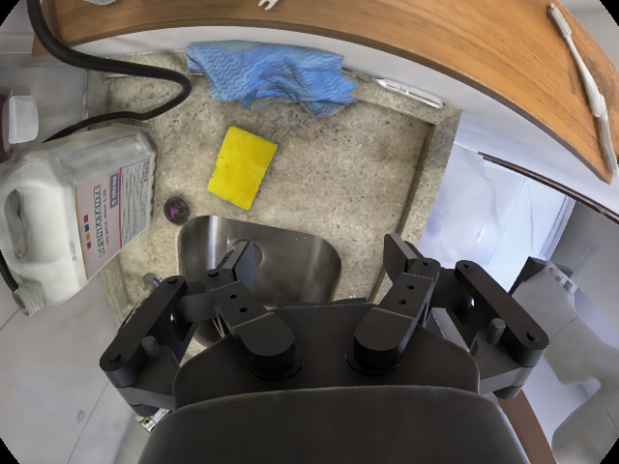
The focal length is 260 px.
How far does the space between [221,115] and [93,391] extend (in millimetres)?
640

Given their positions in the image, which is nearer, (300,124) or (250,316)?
(250,316)

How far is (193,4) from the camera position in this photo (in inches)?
3.90

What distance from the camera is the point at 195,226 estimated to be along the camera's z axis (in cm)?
51.2

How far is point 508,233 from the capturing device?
4.481ft

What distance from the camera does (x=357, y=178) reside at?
1.257ft

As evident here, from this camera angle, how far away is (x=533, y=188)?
1.219m

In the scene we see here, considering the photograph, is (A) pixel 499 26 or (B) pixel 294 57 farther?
(B) pixel 294 57

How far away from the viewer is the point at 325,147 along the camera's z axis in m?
0.363

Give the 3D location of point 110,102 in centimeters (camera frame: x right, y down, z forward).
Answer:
(-35.1, -22.8, 31.5)

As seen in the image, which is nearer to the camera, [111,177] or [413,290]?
[413,290]

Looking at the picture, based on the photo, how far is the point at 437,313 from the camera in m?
1.258

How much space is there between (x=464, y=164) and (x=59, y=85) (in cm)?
157.0

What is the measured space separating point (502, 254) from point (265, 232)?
66.26 inches

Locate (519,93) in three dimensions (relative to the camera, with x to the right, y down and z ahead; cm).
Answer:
(14.2, -9.4, 11.3)

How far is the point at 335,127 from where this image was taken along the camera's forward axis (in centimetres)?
34.9

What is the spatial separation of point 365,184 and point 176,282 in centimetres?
33.6
